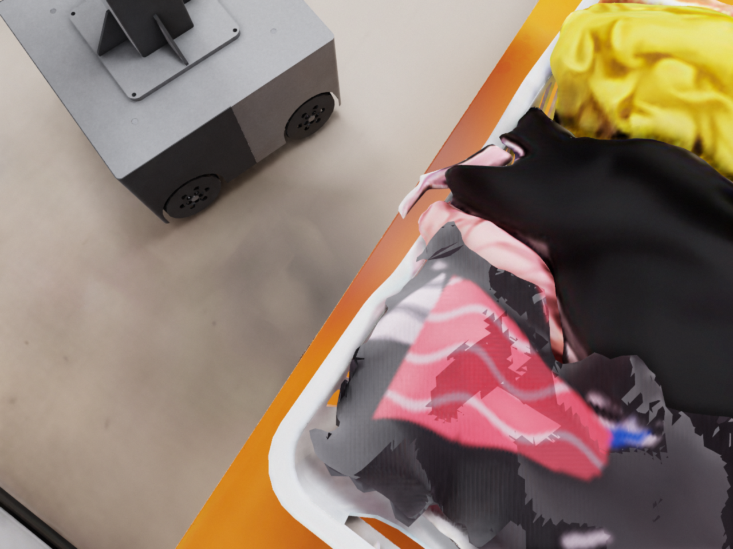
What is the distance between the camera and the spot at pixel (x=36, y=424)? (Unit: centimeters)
117.9
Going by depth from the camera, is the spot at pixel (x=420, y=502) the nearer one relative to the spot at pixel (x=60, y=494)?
yes
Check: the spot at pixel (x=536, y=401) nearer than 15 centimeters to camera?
no
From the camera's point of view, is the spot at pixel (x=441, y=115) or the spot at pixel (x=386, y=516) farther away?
spot at pixel (x=441, y=115)
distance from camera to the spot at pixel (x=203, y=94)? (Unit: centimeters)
104.7
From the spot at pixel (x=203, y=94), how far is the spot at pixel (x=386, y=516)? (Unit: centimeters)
93.0
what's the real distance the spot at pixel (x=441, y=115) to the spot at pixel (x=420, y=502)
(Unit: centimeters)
118.8
